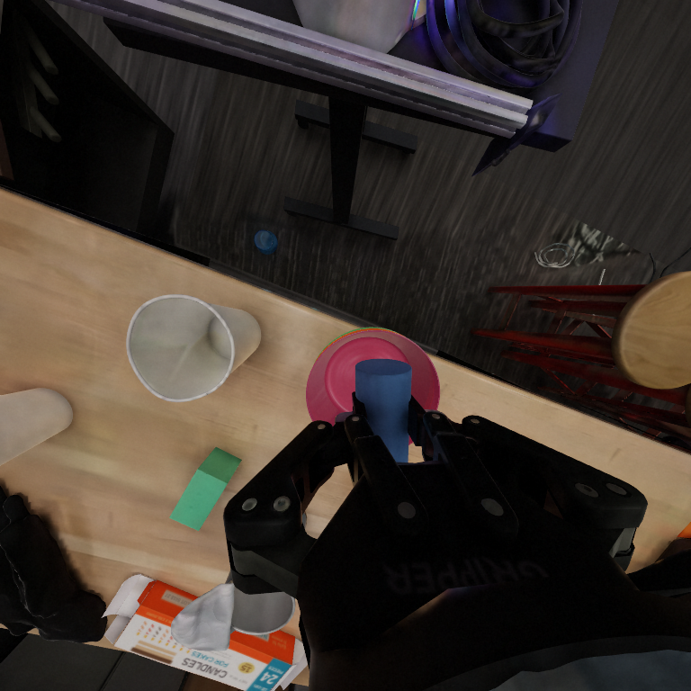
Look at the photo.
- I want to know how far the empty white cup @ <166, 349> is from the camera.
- 0.186 meters
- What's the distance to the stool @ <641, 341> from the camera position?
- 0.602 meters
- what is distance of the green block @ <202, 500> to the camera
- 0.242 meters
